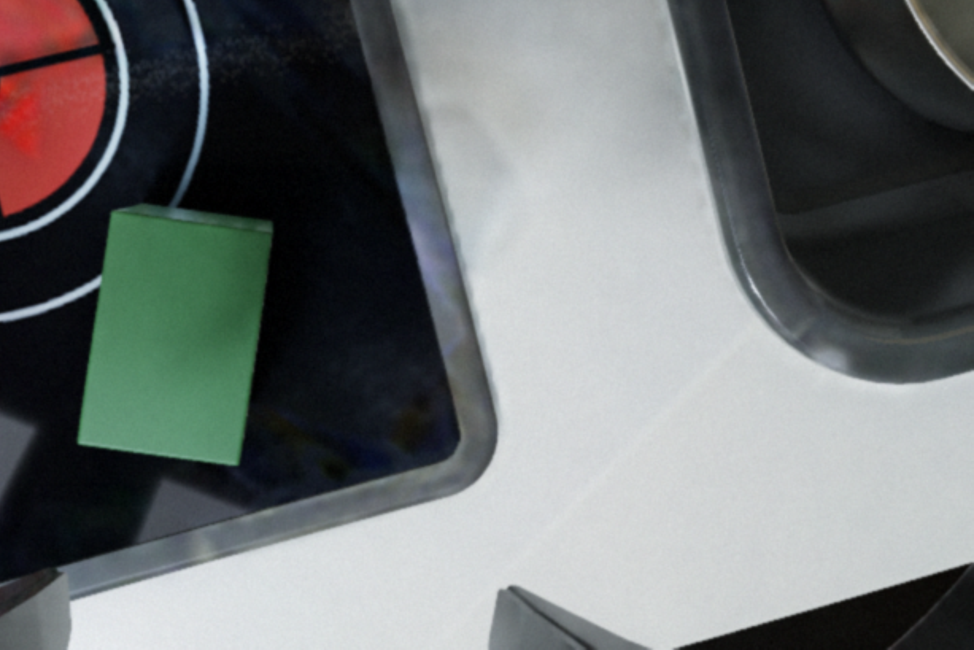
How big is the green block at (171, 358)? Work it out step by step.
Real span ≈ 4.3 cm
Endpoints: (158, 455), (193, 209)
Apparent span = sqrt((193 - 158)^2 + (455 - 209)^2) = 248 px
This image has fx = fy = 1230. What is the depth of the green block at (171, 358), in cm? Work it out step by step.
Depth = focal length * real span / apparent span = 1230 * 4.3 / 248 = 21.3 cm
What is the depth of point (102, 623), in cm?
23.9
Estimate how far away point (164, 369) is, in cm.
19.7
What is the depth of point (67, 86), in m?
0.234
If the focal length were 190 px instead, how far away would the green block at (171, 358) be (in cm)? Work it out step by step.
Depth = focal length * real span / apparent span = 190 * 4.3 / 248 = 3.3 cm
